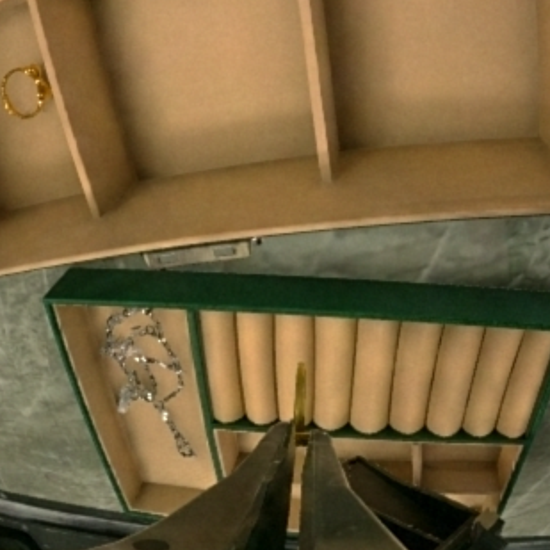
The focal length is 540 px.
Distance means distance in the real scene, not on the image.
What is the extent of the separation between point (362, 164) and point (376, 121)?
0.067 ft

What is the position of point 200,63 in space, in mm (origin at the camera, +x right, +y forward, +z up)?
(-27, 176, 72)

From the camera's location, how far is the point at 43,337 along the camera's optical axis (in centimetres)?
26.3

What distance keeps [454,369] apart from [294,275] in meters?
0.075

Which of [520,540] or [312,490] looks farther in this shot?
[520,540]

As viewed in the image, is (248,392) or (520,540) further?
(520,540)

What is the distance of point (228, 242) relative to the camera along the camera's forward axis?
15.1 cm

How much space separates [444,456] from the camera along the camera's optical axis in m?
0.260

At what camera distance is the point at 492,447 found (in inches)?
9.92

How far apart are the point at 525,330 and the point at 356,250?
0.242ft

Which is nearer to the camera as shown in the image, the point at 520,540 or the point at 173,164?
the point at 173,164

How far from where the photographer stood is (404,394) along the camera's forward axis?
215 mm

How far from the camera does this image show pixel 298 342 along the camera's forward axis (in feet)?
0.686

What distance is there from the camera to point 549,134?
6.13 inches

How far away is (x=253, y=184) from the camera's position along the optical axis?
0.560 ft

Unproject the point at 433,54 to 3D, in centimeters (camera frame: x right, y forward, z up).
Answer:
(4.9, 16.2, 7.3)

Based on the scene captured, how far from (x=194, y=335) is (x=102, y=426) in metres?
0.091

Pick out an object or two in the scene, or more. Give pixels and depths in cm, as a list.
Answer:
- thin silver necklace [129, 396]: 25.1 cm
